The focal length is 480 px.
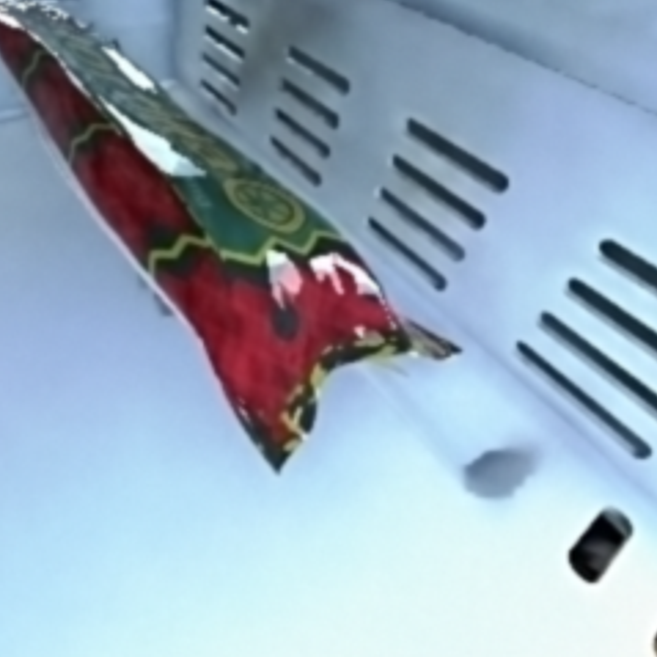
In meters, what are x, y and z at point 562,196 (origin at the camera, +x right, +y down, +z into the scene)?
(0.046, -0.031, 0.105)

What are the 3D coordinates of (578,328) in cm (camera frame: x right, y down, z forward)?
(5.1, -0.5, 11.7)

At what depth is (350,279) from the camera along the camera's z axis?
0.105 metres

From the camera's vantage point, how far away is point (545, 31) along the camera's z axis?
0.296 feet

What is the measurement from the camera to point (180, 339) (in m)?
0.119

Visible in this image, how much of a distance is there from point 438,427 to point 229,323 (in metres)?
0.074

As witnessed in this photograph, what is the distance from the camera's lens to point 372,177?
0.449 feet

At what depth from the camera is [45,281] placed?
0.385 ft

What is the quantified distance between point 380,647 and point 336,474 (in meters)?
0.027

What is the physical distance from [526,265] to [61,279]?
0.117 meters

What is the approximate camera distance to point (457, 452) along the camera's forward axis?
0.131m

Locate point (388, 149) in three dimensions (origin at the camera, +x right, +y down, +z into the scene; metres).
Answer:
(0.015, -0.053, 0.129)

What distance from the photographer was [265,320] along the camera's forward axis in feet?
0.265

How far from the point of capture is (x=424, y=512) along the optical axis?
0.113m

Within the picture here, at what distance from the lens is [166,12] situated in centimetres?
16.8
